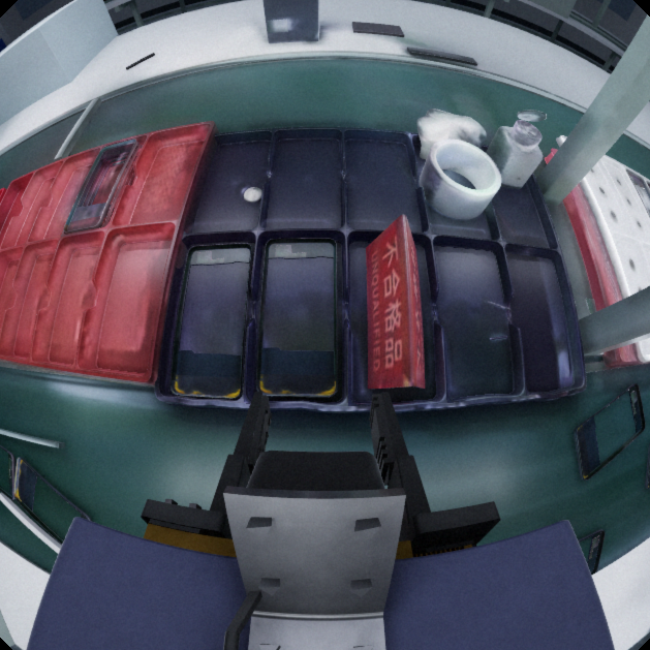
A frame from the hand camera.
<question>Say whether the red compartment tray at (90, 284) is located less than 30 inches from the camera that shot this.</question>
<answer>yes</answer>
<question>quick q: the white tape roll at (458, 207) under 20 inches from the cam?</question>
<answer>yes</answer>
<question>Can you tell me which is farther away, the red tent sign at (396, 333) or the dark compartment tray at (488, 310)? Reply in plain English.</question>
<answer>In this photo, of the red tent sign at (396, 333) and the dark compartment tray at (488, 310), the more distant one is the dark compartment tray.</answer>
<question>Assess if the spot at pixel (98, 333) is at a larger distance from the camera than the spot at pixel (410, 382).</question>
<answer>yes</answer>
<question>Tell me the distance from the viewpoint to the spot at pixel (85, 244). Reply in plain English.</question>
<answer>The distance from the camera to the spot at pixel (85, 244) is 13.0 inches.</answer>
